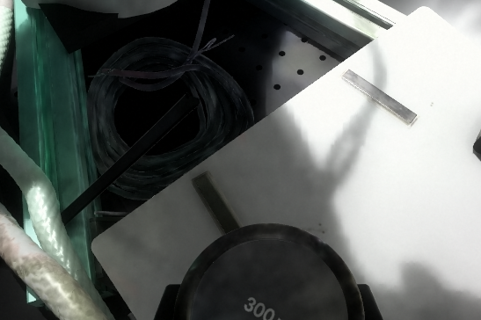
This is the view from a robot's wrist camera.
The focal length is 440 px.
### Looking down the gripper's axis, how far ahead of the tips is the dark cable coil at <221, 90>?
20.9 centimeters

### In the gripper frame, where vertically is the dark cable coil at <221, 90> compared with the gripper's line of pointing?
up: 5.0 centimeters

### For the next grasp on the dark cable coil at <221, 90>, shift left or shift right?
left

